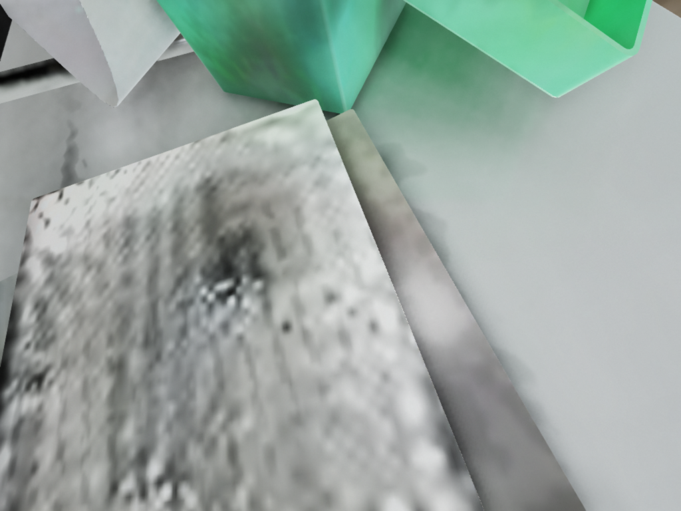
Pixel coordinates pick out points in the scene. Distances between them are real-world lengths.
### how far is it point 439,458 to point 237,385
4.7 centimeters

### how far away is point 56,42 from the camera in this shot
11.4 centimeters

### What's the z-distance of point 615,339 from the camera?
6.1 centimeters

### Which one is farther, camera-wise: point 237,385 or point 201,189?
point 201,189

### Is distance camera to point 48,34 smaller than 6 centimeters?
no

